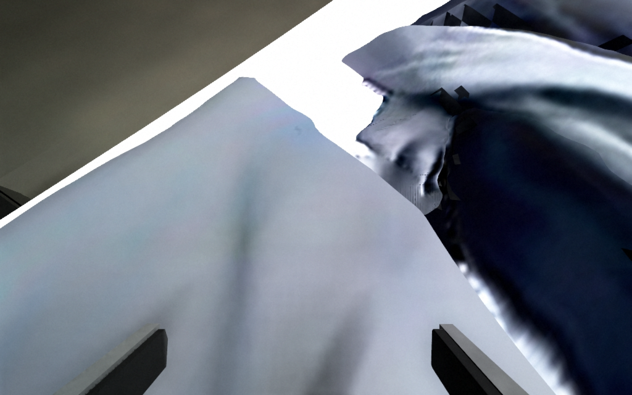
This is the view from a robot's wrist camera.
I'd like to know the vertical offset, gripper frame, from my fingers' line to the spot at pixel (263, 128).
10.1 cm up
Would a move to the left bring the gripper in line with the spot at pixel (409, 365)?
no
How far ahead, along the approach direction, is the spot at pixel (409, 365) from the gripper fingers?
2.7 cm
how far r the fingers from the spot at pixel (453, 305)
8.2 cm
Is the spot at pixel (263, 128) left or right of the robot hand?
left
